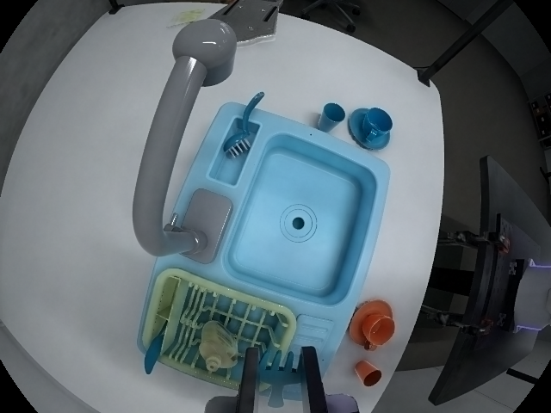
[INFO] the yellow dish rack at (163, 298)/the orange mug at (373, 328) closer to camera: the yellow dish rack
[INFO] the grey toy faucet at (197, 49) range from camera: 8 cm
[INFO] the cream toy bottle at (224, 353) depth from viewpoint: 21 cm
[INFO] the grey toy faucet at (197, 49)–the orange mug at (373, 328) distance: 47 cm
